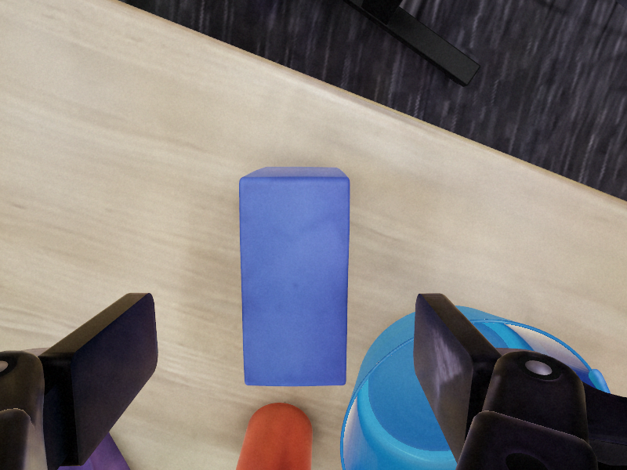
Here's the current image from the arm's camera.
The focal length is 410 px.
Input: From the camera, how far is the blue block at pixel column 296, row 241? No need to be exact.
Output: 5 inches
Input: At what distance from the camera does point column 241, row 39 appear? No need to be exact.
Output: 44 inches
Input: Depth of point column 443, row 49 from the viewer? No need to be exact.
Output: 41 inches
